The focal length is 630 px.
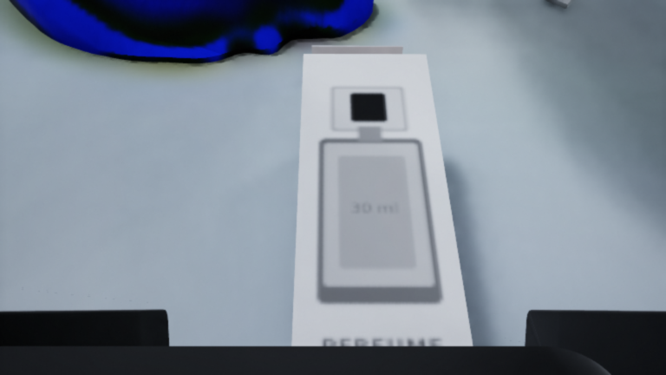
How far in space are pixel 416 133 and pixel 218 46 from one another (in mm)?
125

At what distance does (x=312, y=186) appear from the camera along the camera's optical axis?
0.172 meters

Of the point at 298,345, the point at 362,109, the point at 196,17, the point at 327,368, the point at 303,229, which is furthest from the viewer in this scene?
the point at 196,17

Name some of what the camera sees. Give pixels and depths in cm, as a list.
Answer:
- white box [349, 136]: 18.5 cm

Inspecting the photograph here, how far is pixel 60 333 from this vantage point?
0.073m

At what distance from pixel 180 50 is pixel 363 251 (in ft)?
0.519

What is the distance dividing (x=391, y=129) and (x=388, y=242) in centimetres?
4.1

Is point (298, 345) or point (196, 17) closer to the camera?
point (298, 345)

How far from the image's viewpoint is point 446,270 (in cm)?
15.5

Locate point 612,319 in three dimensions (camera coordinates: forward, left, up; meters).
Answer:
(0.082, -0.036, -0.017)

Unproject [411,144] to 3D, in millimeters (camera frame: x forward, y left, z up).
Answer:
(183, -23, 12)

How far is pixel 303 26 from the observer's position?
0.283 metres

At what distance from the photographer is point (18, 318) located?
6.4 cm

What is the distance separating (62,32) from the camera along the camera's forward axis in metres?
0.278

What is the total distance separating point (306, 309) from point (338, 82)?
82mm

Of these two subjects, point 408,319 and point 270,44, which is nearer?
point 408,319

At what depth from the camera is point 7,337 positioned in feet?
0.204

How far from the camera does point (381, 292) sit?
0.151 metres
